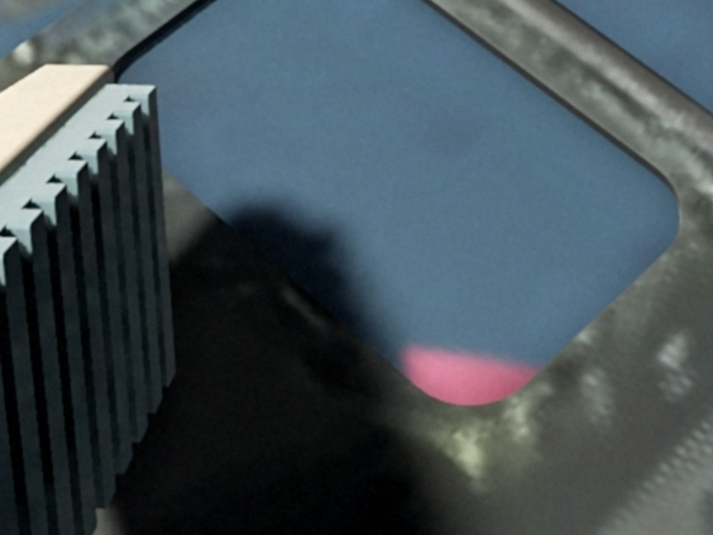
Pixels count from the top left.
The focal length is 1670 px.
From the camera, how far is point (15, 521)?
7.6 centimeters

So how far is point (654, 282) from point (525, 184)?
1.3 centimeters

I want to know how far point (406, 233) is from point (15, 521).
4.8 centimeters

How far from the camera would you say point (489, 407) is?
10.9 centimeters

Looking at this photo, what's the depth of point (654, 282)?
11.3 centimeters

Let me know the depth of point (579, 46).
12.4 centimeters

